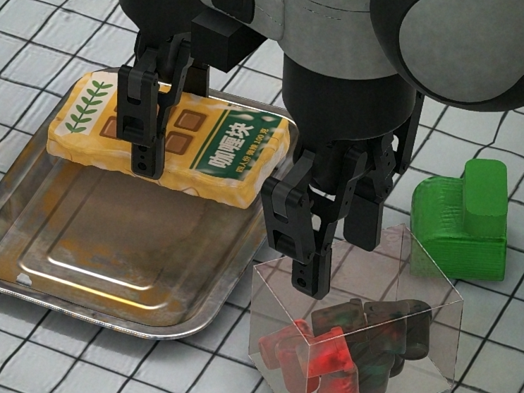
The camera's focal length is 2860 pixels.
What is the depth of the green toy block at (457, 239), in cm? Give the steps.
Physical span ≈ 7.2 cm
Opposite edges: (457, 278), (459, 177)
Apparent span = sqrt((459 - 457)^2 + (278 - 177)^2) = 101 px
Depth = focal length * physical span / apparent span = 2860 * 7.2 / 101 = 203.9 cm
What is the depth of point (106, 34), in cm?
212.4
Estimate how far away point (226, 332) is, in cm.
187.9
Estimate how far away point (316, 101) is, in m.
1.565
